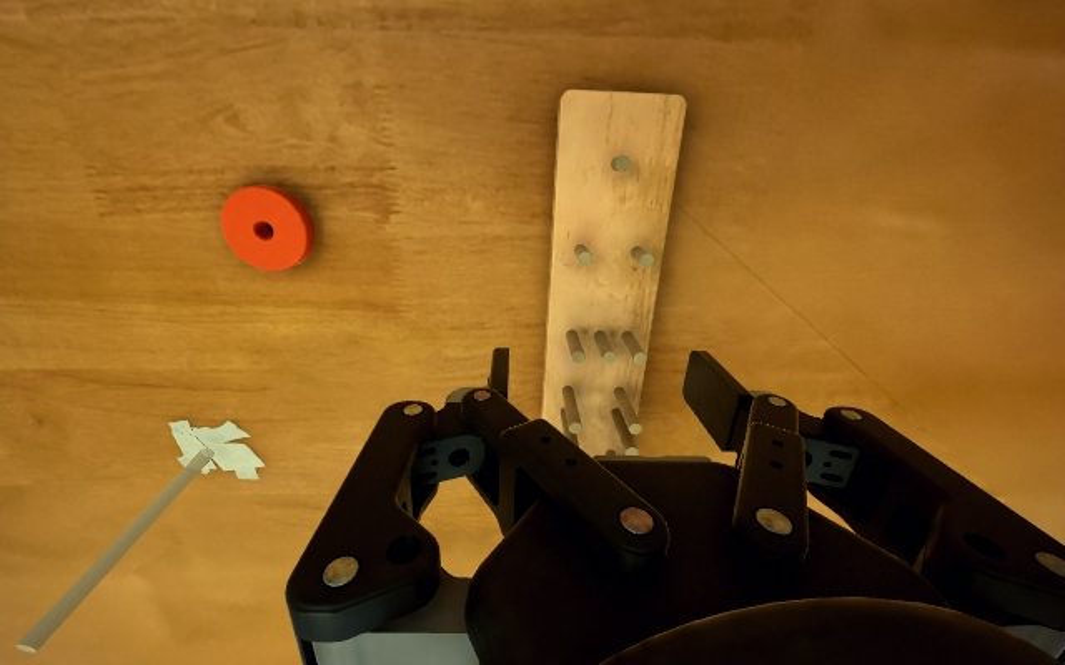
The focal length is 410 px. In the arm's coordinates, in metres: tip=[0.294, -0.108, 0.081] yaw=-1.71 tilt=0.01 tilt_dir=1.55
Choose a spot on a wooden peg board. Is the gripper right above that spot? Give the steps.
Wooden peg board: pixel (593, 188)
Where the gripper would land: (583, 330)
Offset right in the image ≈ -0.001 m
Offset up in the image ≈ 0.067 m
Image right, in the arm's axes = (cos(yaw), sin(yaw)) = (cos(-1.71), sin(-1.71)) = (-0.139, -0.990)
Image up, in the arm's axes = (-sin(yaw), cos(yaw)) = (0.990, -0.139)
Move = offset right · image right + offset up · image up = -0.001 · (-0.139, -0.990) + 0.067 · (0.990, -0.139) = (0.066, -0.008) m
Target = tip + move = (0.294, -0.108) + (0.066, -0.008) = (0.360, -0.116) m
Length of the move = √(0.066² + (-0.008)²) = 0.066 m
Lined up (within 0.02 m)? 0.066 ≥ 0.02, so no
